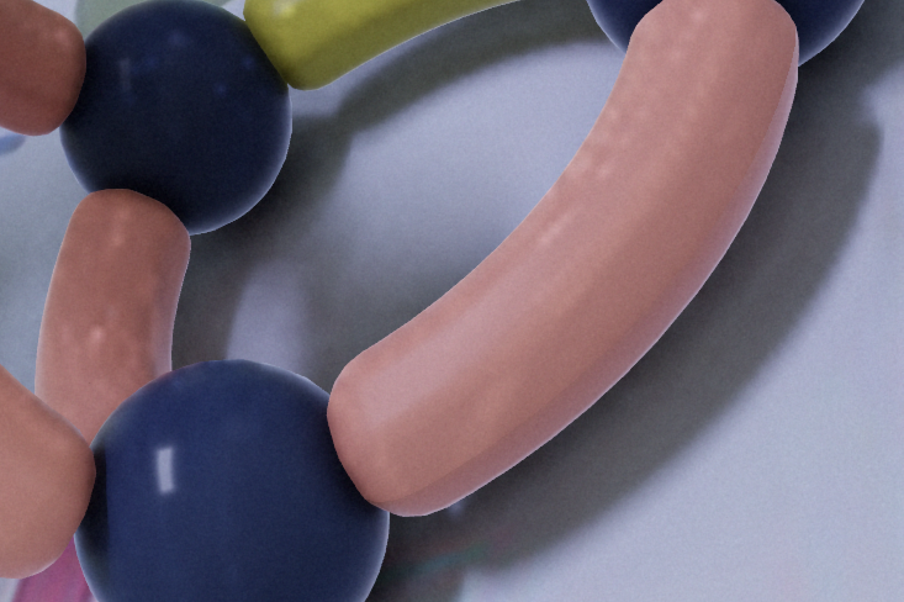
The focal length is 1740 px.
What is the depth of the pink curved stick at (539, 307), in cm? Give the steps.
Actual size ≈ 6.9 cm
Edge pixels: (372, 504), (789, 16)
Size in pixels = √((789 - 372)² + (504 - 16)²) = 642 px
Distance = focal length × actual size / size in pixels = 1740 × 6.9 / 642 = 18.7 cm
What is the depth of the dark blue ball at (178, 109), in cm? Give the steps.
Actual size ≈ 3.2 cm
Edge pixels: (85, 72), (287, 153)
Size in pixels = √((287 - 85)² + (153 - 72)²) = 218 px
Distance = focal length × actual size / size in pixels = 1740 × 3.2 / 218 = 25.5 cm
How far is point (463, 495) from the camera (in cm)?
18.4
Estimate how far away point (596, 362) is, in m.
0.176
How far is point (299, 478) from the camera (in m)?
0.180
